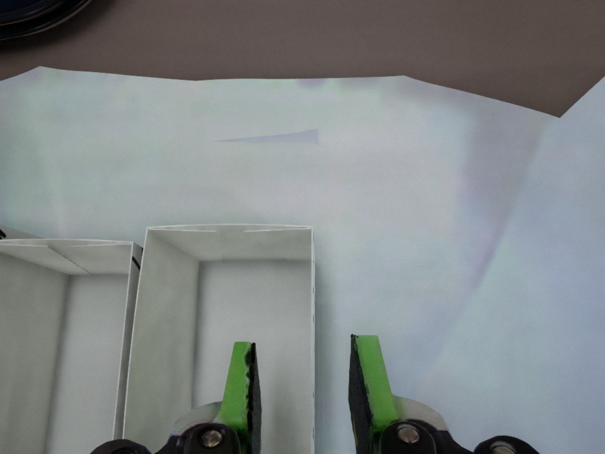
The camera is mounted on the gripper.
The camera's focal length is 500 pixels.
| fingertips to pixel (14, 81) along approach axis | 7 centimeters |
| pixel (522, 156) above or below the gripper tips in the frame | above |
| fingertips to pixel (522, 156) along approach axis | 5 centimeters |
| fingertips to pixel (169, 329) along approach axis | 2 centimeters |
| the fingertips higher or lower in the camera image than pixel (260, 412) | higher |
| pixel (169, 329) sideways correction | 5 centimeters left |
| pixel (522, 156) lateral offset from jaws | 8 centimeters right |
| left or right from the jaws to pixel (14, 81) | left |
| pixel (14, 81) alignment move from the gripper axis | 11 centimeters left, 8 centimeters up |
